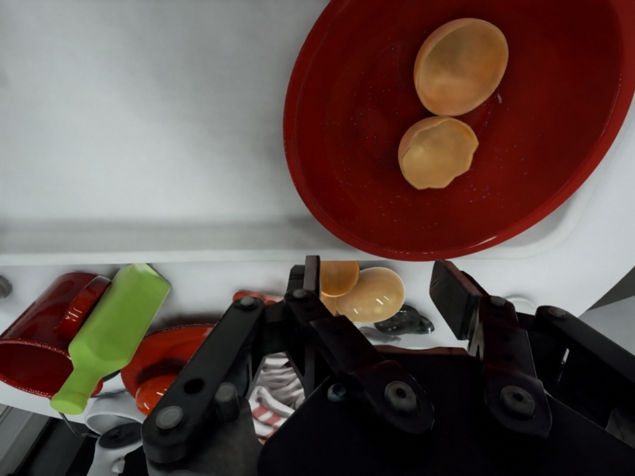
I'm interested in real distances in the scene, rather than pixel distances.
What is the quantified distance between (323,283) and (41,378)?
27.1 centimetres

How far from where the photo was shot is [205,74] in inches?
7.84

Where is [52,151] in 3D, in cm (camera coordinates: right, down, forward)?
(-18.7, -6.1, 23.2)

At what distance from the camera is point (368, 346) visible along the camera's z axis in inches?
3.50

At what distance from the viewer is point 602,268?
0.970ft

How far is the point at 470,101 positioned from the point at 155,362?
404 mm

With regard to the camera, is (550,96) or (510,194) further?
(510,194)

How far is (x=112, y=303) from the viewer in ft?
0.855

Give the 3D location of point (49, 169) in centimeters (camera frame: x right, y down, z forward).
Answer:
(-19.6, -5.0, 24.0)

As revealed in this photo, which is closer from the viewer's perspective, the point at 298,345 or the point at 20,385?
the point at 298,345

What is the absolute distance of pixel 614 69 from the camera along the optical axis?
0.145 meters

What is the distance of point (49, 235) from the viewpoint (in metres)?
0.266

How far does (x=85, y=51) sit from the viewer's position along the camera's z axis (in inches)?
7.59

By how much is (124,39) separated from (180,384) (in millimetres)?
201

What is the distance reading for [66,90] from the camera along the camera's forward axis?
20.6 cm

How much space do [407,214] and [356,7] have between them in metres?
0.128

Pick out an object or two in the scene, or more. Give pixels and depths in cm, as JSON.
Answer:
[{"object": "green bottle", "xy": [115, 325], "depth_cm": 25.3}, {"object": "eggshell", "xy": [439, 157], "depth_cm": 21.5}]

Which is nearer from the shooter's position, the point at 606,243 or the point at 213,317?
the point at 606,243
